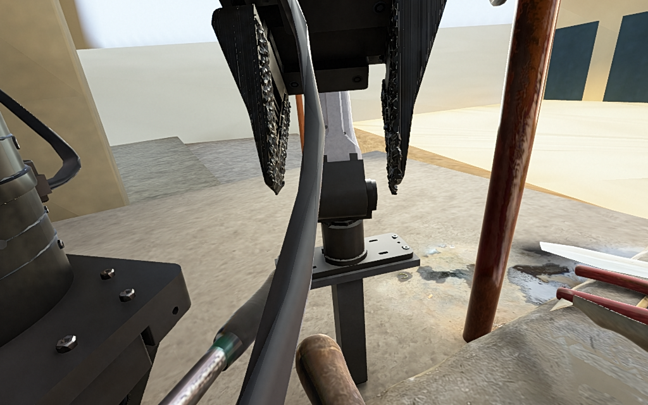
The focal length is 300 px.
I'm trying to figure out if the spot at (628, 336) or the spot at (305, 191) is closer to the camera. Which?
The spot at (305, 191).
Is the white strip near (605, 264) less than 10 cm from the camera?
No
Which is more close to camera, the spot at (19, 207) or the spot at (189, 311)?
The spot at (19, 207) is closer to the camera.
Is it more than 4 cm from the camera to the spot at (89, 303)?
Yes
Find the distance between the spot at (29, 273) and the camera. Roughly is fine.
It's 7 cm away.
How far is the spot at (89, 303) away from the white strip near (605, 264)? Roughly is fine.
Estimated: 33 cm.
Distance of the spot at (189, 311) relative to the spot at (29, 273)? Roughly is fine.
Roughly 81 cm in a straight line.
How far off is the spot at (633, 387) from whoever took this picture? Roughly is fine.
25 cm from the camera.
